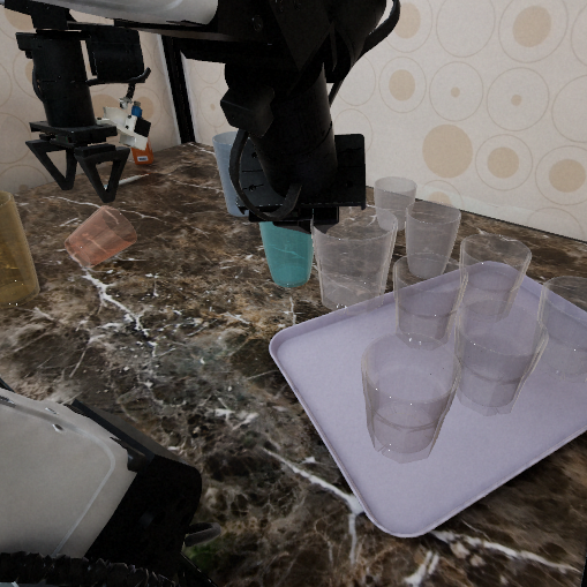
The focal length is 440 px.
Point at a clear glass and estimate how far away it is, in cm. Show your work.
Location: (359, 246)
Endpoints: (317, 263), (391, 257)
Apparent span = √((391 − 317)² + (263 − 257)²) = 74 px
Physical span ≈ 7.1 cm
Depth = focal length × physical span / apparent span = 440 × 7.1 / 74 = 42.2 cm
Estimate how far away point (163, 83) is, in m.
1.19
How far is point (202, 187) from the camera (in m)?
0.95
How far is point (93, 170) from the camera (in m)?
0.58
